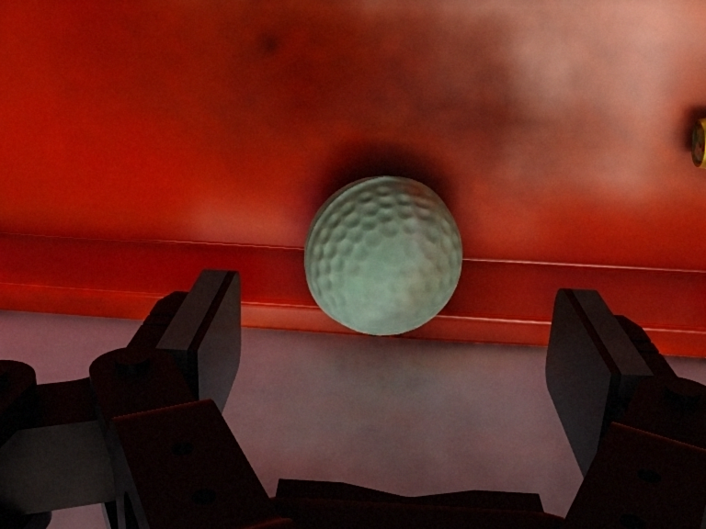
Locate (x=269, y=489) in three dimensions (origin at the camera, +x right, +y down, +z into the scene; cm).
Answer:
(-1.8, 4.9, 17.2)

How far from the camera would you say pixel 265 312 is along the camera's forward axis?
0.219 m

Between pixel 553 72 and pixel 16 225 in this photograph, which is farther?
pixel 16 225

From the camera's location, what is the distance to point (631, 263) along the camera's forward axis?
0.719 feet

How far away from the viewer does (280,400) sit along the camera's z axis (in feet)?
0.643

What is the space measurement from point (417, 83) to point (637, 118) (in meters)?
0.056

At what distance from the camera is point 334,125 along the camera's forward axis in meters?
0.204

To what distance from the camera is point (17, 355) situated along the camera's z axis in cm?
20.7

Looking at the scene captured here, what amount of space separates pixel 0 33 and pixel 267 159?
7.4 centimetres

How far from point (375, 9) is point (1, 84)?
100mm

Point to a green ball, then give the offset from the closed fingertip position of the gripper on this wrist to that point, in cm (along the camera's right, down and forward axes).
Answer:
[386, 275], offset (-0.1, -1.0, 2.3)

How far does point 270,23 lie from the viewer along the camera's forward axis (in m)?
0.191

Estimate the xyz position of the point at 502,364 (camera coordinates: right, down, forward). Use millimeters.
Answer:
(40, 27, 212)

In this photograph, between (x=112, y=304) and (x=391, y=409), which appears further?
(x=112, y=304)

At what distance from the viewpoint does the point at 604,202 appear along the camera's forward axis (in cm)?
21.0

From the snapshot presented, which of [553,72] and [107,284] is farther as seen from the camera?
[107,284]

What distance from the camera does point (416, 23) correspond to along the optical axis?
18.9 cm

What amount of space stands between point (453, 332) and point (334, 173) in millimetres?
55
